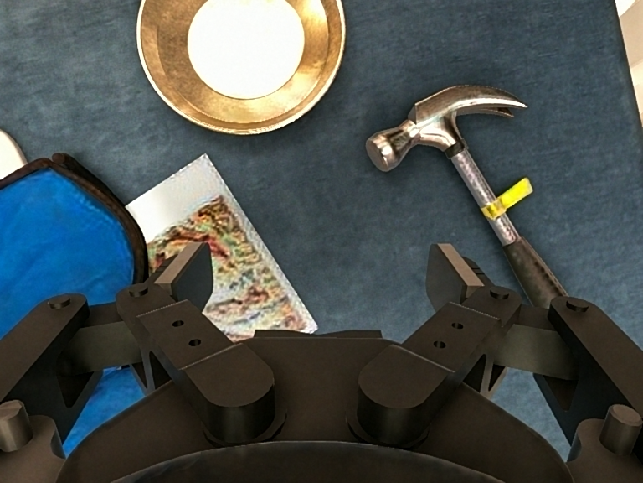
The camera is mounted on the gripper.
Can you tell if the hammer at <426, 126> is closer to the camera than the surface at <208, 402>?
No
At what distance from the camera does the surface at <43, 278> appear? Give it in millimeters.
Maybe 231 millimeters.
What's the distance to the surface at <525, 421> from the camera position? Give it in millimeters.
The camera is 266 millimeters from the surface at <525, 421>.
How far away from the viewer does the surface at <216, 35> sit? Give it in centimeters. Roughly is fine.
27 centimeters, roughly.
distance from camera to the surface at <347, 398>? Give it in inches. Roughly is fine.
It's roughly 3 inches from the lens.
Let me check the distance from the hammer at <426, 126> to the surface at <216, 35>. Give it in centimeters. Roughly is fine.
It's about 16 centimeters.
